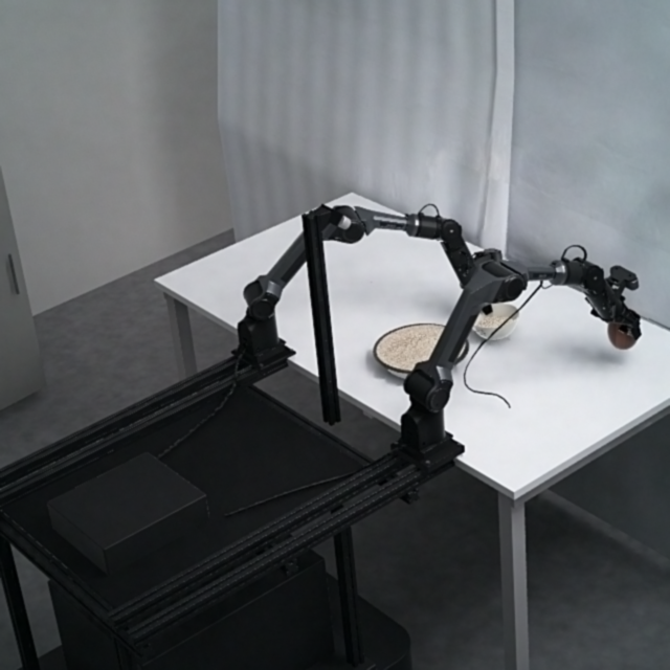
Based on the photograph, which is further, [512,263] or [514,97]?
[514,97]

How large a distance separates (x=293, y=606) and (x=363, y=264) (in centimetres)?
109.6

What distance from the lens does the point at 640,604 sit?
4.17 m

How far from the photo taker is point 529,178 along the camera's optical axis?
163.19 inches

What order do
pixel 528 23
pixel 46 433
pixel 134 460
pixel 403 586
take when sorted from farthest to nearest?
pixel 46 433 → pixel 403 586 → pixel 528 23 → pixel 134 460

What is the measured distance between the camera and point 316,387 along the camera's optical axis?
204.57 inches

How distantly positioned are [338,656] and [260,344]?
769 millimetres

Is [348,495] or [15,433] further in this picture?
[15,433]

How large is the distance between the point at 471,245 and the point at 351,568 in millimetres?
1157

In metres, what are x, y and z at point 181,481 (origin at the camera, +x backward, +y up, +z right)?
(-3.436, -0.315, -0.330)

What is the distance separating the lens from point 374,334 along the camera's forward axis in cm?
399.5

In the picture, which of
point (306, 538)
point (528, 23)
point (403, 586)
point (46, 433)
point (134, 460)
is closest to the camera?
point (306, 538)

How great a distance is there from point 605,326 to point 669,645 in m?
0.83

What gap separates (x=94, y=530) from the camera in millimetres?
3312

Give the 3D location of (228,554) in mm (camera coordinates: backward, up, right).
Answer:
(-3279, -451, -218)

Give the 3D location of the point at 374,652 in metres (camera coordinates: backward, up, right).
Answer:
(-3.810, -0.759, 0.094)

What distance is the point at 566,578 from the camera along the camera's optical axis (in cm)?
428.1

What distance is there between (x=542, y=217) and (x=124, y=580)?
1540 millimetres

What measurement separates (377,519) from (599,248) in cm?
107.4

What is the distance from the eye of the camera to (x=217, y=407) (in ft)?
12.47

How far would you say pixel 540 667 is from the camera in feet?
13.12

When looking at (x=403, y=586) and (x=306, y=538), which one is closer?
(x=306, y=538)

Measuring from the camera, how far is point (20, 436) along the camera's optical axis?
200.79 inches
